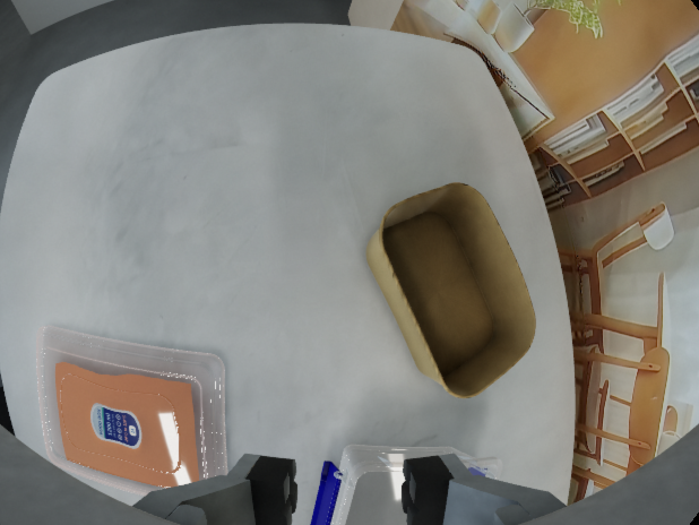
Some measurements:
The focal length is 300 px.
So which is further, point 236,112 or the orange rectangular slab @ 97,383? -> point 236,112
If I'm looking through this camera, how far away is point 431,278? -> approx. 27.2 cm
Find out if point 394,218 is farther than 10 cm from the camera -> yes
